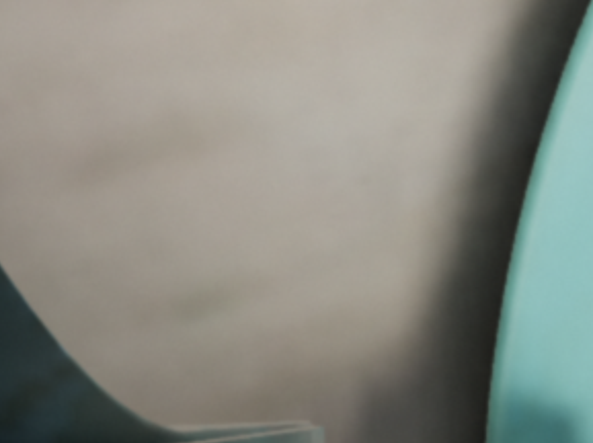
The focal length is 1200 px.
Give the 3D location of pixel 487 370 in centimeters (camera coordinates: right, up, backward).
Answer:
(2.1, -1.6, -13.1)

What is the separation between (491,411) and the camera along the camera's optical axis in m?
0.12

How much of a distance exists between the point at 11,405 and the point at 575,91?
0.297 ft

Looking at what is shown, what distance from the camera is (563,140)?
11.4 cm

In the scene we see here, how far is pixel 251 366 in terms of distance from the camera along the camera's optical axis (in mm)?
125

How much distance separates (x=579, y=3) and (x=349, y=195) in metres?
0.03

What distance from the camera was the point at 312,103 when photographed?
0.404 ft

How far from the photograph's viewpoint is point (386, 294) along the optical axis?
0.13 meters

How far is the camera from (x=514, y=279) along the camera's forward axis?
0.12 metres

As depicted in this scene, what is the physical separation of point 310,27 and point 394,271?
0.090 feet

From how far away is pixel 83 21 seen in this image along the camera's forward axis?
11.7 cm

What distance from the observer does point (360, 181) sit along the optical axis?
125mm

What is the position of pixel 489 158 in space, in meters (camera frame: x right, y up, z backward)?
(0.021, 0.007, -0.128)

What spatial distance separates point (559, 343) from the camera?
0.12 metres

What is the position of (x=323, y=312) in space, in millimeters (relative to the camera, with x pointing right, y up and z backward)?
(3, -10, -126)
